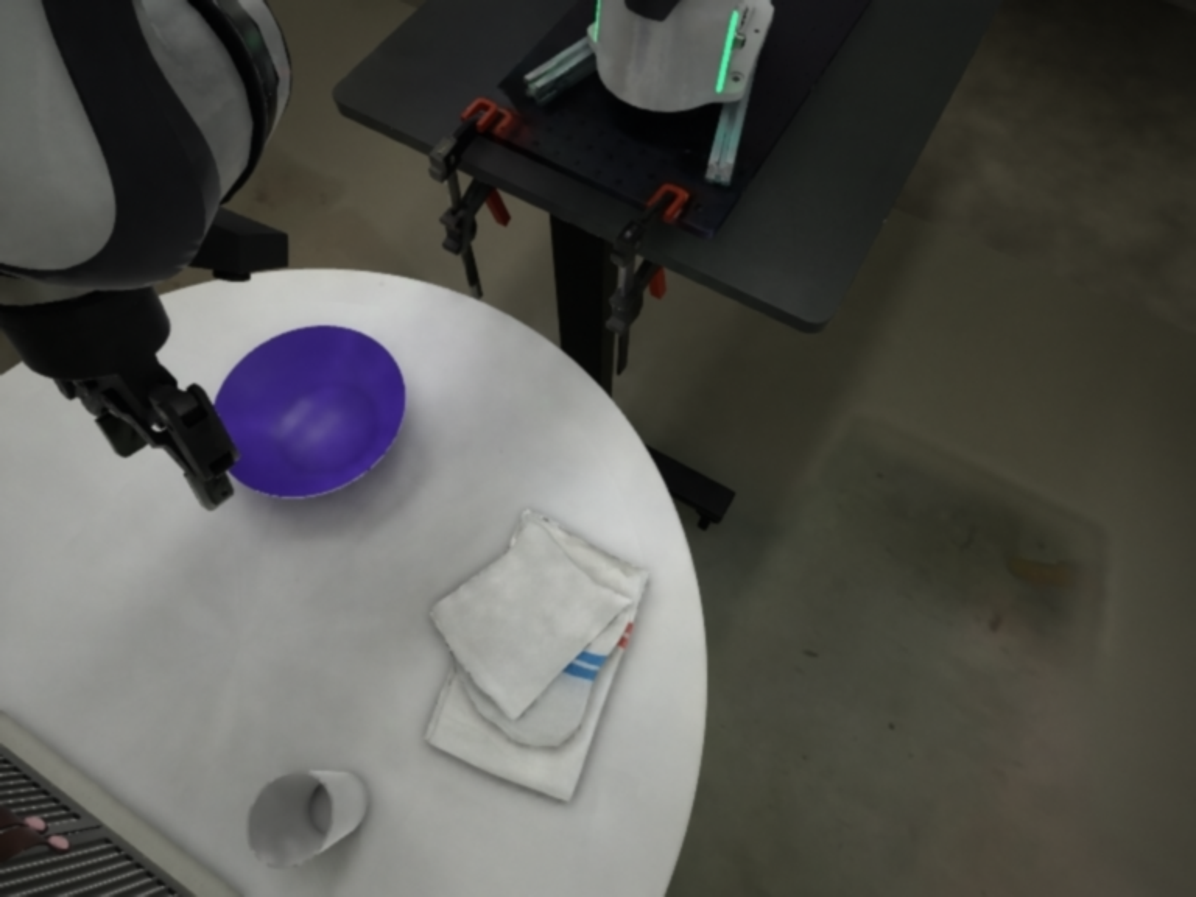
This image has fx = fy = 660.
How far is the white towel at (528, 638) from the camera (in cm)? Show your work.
Real size ≈ 15.6 cm
Opposite edges: (474, 703), (584, 573)
Size in the image = √((584 - 474)² + (703 - 573)²) = 170 px
Distance = focal length · real size / size in the image = 660 · 15.6 / 170 = 60.6 cm
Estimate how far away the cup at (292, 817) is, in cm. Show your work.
Real size ≈ 10.3 cm
Opposite edges: (249, 847), (356, 775)
Size in the image = √((356 - 249)² + (847 - 775)²) = 129 px
Distance = focal length · real size / size in the image = 660 · 10.3 / 129 = 52.7 cm
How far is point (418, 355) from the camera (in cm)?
77.3
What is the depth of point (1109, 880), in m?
1.19
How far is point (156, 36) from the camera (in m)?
0.21
